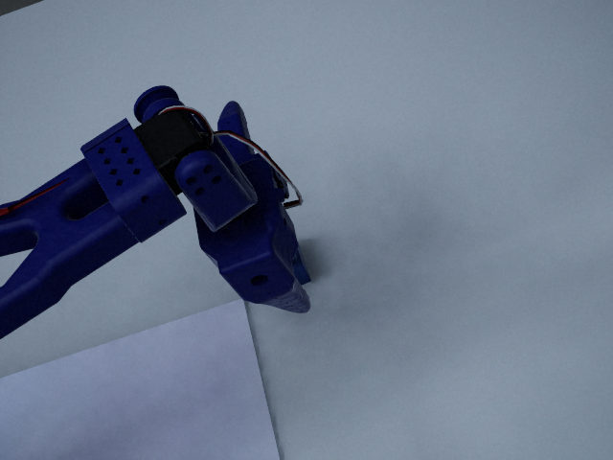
Does the camera see the spot at pixel (11, 3) from a shorter distance than the spot at pixel (73, 345)?

no

Can you tell how much farther the camera is from the spot at pixel (501, 40) than from the spot at pixel (589, 373)?

The spot at pixel (501, 40) sits 14.9 cm further back.

the depth at the spot at pixel (465, 328)?

Estimated at 90.8 cm.

What distance is there between the spot at pixel (11, 3) and the spot at pixel (573, 85)?

The distance is about 144.2 cm.

